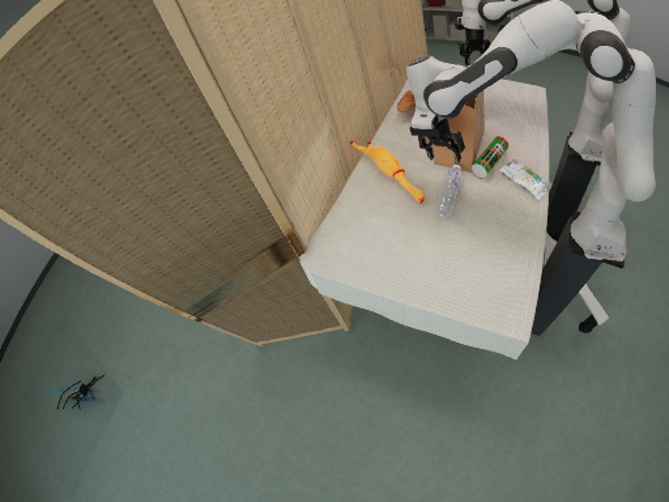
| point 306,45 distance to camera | 87.7 centimeters |
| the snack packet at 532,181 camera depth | 97.5 centimeters |
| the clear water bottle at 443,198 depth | 98.2 centimeters |
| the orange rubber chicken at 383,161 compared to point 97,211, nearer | point 97,211 |
